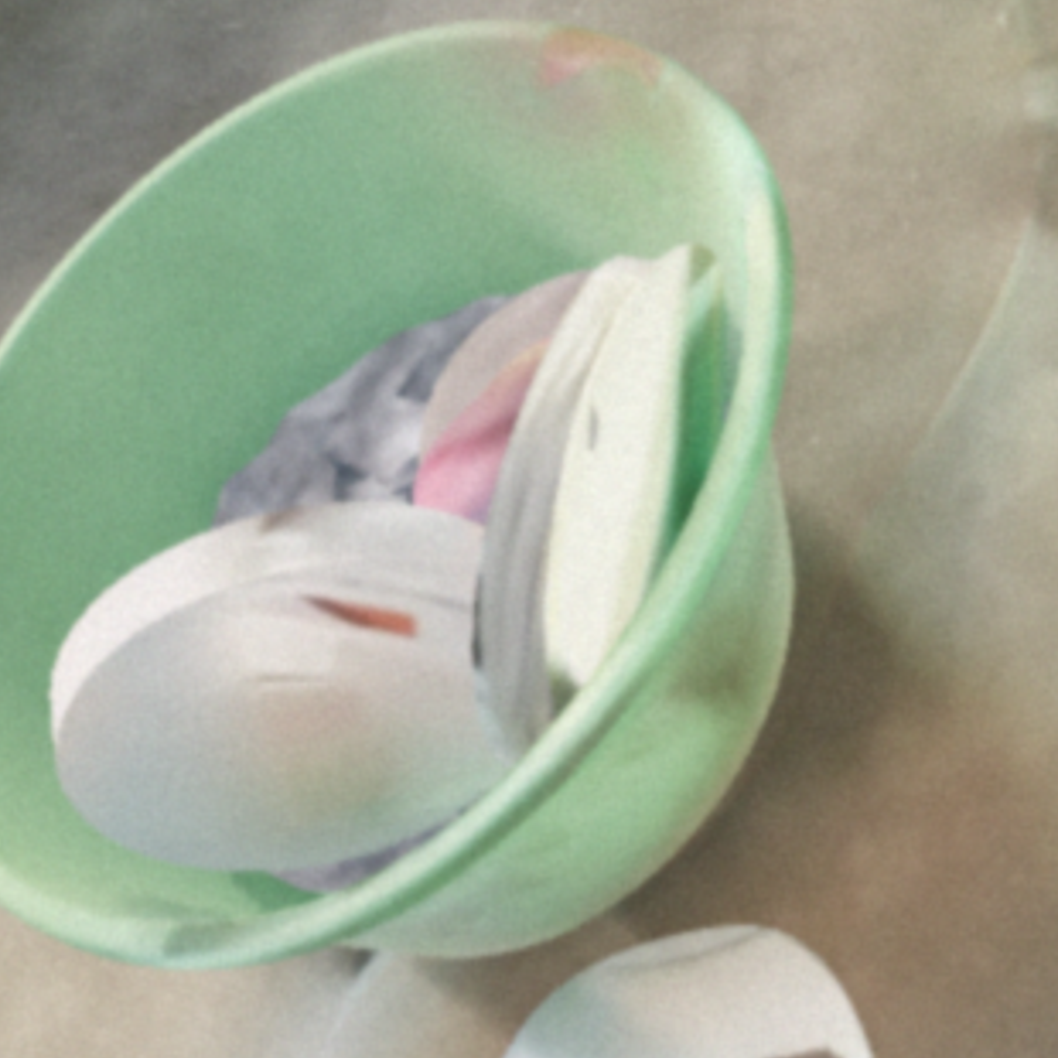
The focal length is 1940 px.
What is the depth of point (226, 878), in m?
0.919
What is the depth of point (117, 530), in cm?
99.1
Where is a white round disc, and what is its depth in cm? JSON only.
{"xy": [240, 677], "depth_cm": 73.5}
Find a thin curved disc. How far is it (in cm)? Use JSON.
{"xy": [510, 523], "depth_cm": 66.0}
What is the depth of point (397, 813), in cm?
83.1
